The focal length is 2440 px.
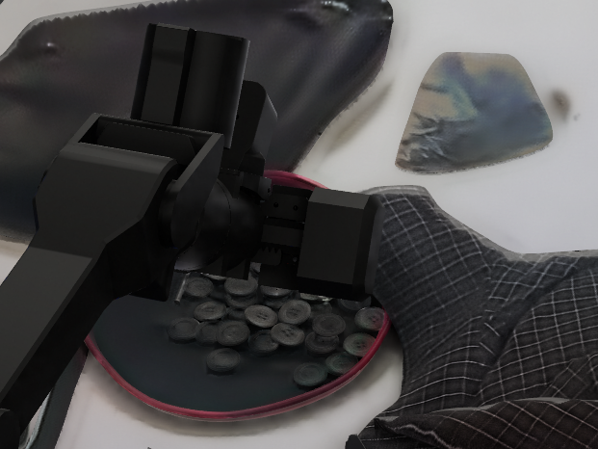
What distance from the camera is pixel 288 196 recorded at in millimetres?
1420

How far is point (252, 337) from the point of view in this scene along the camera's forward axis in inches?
70.61

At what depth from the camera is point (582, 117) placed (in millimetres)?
1974

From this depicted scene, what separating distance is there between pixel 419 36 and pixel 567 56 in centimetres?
13.0

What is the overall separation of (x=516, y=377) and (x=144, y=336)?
12.01 inches

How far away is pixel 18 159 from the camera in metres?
1.913

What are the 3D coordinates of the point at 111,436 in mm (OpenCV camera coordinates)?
(-133, 151, 1735)

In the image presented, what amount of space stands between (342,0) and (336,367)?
0.435 m

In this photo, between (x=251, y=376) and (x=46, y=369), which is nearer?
(x=46, y=369)

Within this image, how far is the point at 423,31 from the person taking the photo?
208.3 cm

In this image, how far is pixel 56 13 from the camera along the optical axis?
2.150 metres

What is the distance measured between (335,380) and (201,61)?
47.7 centimetres

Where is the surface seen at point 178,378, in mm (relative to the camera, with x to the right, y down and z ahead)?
(-87, 111, 1773)

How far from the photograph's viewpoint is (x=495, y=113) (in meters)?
1.968

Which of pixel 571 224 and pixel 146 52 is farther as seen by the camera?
pixel 571 224

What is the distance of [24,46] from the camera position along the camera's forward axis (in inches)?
79.42
